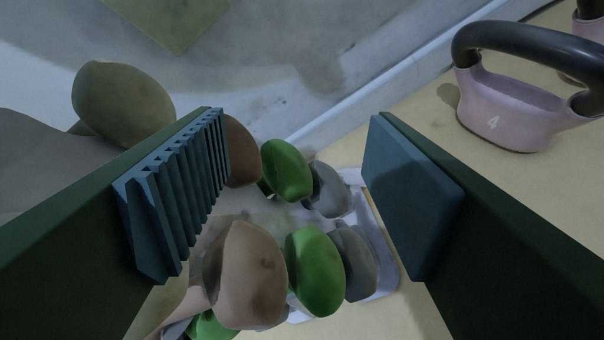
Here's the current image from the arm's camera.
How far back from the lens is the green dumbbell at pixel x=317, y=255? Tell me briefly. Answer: 20.9 centimetres or so.
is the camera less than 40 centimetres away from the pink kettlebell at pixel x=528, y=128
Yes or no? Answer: Yes.
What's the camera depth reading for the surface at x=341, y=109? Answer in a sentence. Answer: I'd say 41.0 centimetres.
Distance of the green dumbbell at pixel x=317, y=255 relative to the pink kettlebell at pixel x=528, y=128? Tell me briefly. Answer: Around 29.6 centimetres, point to point.
